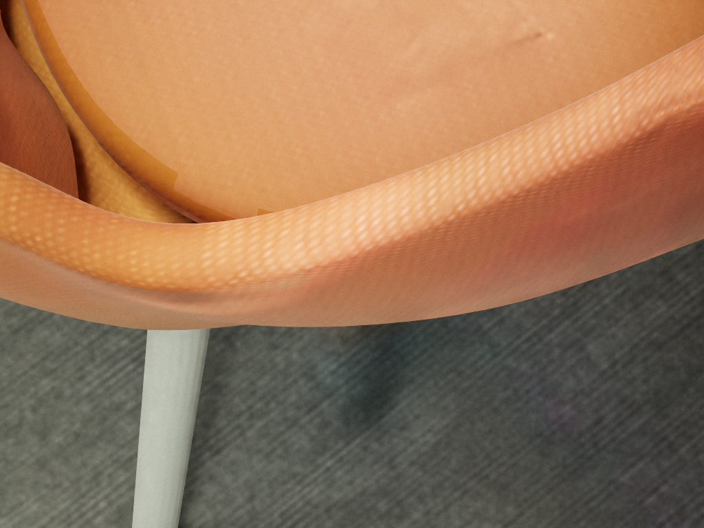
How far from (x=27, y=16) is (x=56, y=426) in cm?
43.4

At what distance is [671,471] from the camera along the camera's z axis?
1.751m

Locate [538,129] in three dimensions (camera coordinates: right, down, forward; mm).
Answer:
(81, -59, 1140)

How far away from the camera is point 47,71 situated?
1490 millimetres

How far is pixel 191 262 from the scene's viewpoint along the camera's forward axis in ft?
3.613

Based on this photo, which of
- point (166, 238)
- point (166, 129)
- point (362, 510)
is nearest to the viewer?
point (166, 238)

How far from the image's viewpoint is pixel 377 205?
1109 mm

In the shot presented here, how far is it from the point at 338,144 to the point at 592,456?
1.564 feet

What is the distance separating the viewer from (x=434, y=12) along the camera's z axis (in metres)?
1.379

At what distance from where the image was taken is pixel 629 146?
1156 millimetres

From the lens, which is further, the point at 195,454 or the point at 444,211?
the point at 195,454

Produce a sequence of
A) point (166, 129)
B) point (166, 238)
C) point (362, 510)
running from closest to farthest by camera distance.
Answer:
point (166, 238) < point (166, 129) < point (362, 510)

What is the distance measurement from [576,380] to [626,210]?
56.2cm

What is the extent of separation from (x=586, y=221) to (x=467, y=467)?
0.566 m

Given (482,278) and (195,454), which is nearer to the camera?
(482,278)

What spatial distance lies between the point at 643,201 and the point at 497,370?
0.565 m

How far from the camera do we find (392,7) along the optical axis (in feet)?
4.528

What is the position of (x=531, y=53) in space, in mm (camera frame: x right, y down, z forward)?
(94, -110, 1370)

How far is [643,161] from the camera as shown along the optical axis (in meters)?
1.178

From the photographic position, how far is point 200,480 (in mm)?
1753

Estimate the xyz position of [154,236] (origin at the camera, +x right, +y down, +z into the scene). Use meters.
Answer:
(-0.083, -0.012, 1.102)

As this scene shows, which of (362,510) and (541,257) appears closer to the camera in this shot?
(541,257)

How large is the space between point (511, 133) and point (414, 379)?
0.652 meters
